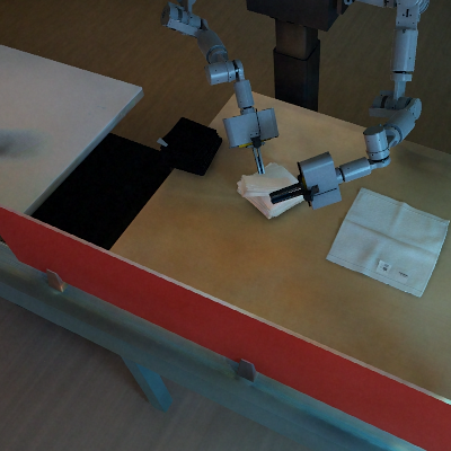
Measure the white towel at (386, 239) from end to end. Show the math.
Actual span ≈ 30.7 cm
Edge pixels: (342, 221), (437, 260)
Apparent span = √((437 − 342)² + (260 − 221)²) = 103 px
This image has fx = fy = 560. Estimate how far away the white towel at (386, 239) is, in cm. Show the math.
Depth = focal length × actual span / apparent span = 560 × 30.7 / 103 = 166.9 cm
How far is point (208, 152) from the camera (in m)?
1.843
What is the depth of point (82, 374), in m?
2.244
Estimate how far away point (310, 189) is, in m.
1.541
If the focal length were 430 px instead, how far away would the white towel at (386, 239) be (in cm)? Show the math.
Depth = focal length × actual span / apparent span = 430 × 30.7 / 103 = 128.2 cm
